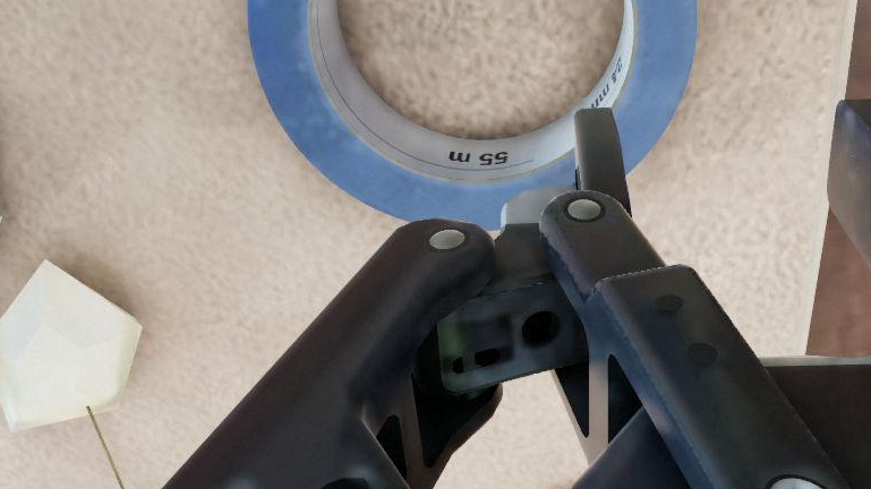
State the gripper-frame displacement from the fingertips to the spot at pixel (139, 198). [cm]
left 15.3 cm, down 5.6 cm and forward 8.2 cm
